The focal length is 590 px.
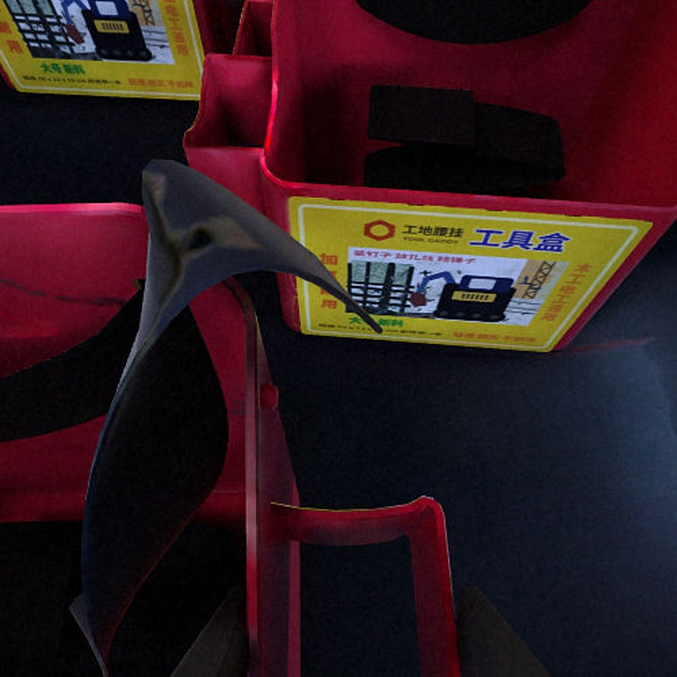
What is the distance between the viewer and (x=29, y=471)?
0.697ft

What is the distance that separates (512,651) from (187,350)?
7.0cm

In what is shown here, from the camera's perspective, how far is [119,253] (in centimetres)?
10.0

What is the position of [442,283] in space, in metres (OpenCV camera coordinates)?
(0.044, -0.023, 0.249)

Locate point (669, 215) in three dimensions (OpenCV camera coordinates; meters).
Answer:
(0.113, -0.042, 0.200)

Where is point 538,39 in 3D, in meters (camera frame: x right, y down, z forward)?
(0.090, -0.135, 0.265)

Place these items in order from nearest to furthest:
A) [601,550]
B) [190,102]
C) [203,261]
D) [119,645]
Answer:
1. [203,261]
2. [119,645]
3. [601,550]
4. [190,102]

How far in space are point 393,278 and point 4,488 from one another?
17.7 centimetres

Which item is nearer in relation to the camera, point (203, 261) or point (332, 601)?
point (203, 261)

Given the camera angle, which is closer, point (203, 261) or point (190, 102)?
point (203, 261)

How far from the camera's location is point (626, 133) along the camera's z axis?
25.3cm

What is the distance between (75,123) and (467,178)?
25.4cm

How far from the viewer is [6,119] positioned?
0.37m

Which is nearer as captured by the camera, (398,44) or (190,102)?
(398,44)

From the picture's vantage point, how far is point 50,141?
361 millimetres

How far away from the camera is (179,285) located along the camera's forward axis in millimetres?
73

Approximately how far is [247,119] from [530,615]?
24.3 centimetres

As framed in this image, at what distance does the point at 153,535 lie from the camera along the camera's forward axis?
104 millimetres

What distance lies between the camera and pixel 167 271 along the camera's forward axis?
76 mm

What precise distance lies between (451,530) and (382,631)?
5.2cm

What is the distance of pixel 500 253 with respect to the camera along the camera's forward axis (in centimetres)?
22.6

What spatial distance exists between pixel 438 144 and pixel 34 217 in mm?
199

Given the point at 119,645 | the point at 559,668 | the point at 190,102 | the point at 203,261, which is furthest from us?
the point at 190,102
